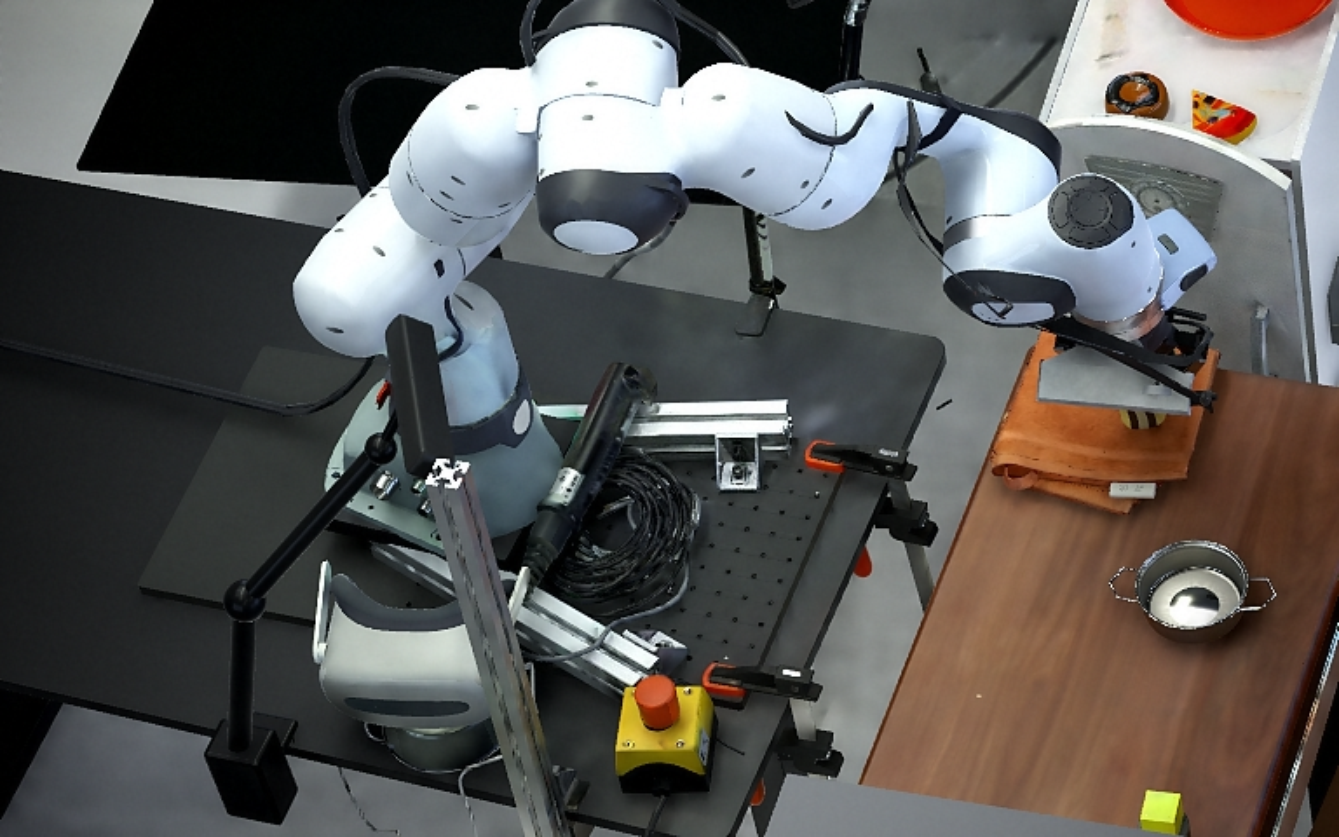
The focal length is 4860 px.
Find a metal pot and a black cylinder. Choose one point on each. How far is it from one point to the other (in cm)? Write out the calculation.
Metal pot: at (1200, 586), depth ~ 428.0 cm
Black cylinder: at (583, 454), depth ~ 444.6 cm
Gap in the image plane ~ 55.8 cm
Depth gap = 444.6 - 428.0 = 16.6 cm
Distance = sqrt(gap in the image plane**2 + depth gap**2) = sqrt(55.8**2 + 16.6**2) = 58.2 cm
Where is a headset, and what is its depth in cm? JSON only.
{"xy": [361, 666], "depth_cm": 426.8}
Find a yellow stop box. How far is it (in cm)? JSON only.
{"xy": [679, 754], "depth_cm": 424.7}
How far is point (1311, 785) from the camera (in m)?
4.796
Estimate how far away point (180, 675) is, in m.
4.474
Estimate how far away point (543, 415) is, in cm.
451.2
